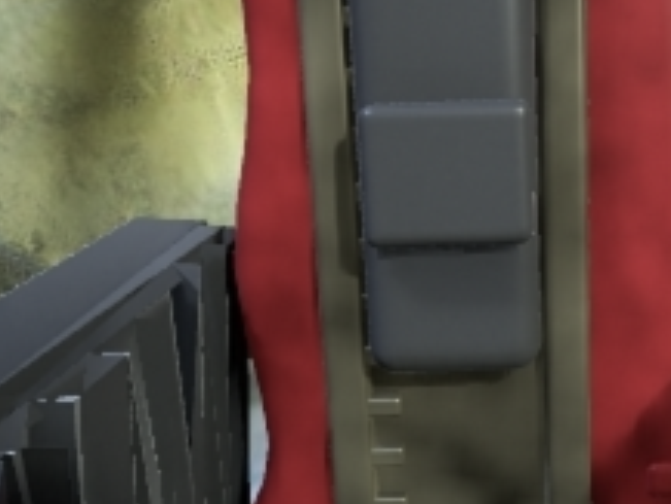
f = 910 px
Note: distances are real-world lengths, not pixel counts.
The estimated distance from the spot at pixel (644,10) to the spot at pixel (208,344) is 41 millimetres.
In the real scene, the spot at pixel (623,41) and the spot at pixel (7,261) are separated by 138 millimetres, point to point.
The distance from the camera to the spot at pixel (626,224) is 68 millimetres.
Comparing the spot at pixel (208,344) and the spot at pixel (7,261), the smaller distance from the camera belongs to the spot at pixel (208,344).
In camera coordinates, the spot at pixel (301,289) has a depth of 72 millimetres.
